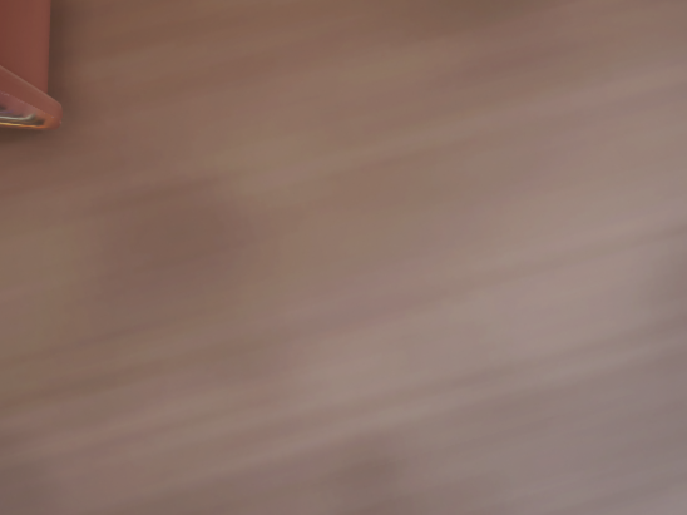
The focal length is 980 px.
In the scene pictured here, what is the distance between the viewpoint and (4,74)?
0.139m

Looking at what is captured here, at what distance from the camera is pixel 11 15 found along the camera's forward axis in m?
0.158

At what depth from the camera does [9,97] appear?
0.143 meters

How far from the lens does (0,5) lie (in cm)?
14.9

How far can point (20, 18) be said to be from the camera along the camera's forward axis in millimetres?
166

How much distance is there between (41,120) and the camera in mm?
178

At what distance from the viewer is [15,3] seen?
0.527 ft
